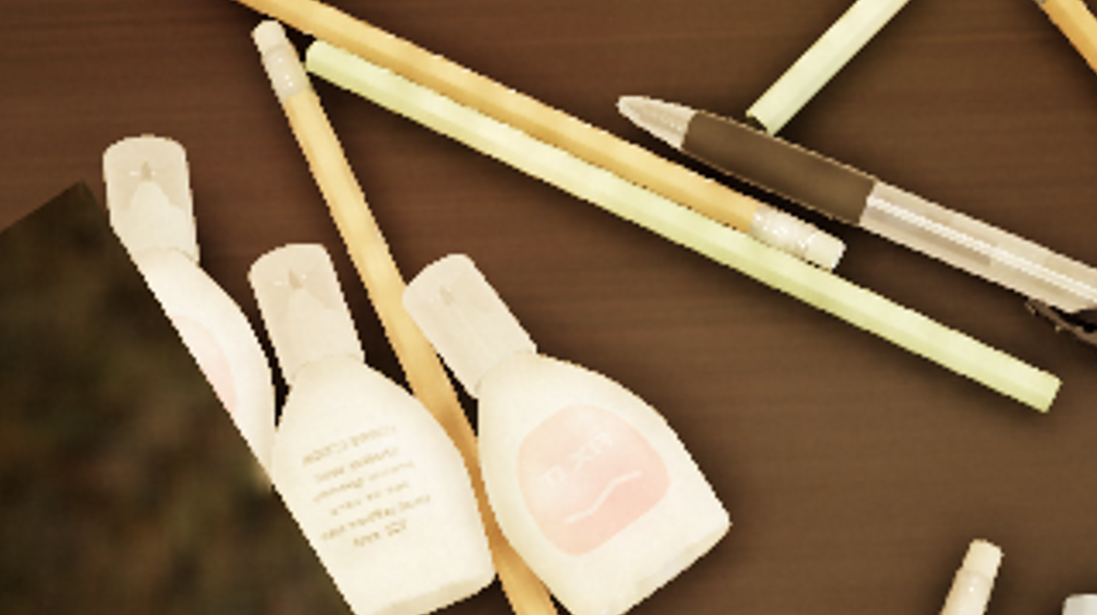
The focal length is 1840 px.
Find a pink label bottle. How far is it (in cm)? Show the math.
Location: (596, 548)
Edge pixels: (497, 361), (664, 583)
Apparent size = sqrt((664 - 497)^2 + (583 - 361)^2) = 278 px
Actual size: about 5.5 cm
Depth = focal length * actual size / apparent size = 1840 * 5.5 / 278 = 36.4 cm
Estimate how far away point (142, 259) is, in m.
0.369
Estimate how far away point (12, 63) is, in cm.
40.1
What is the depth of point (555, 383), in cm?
35.9
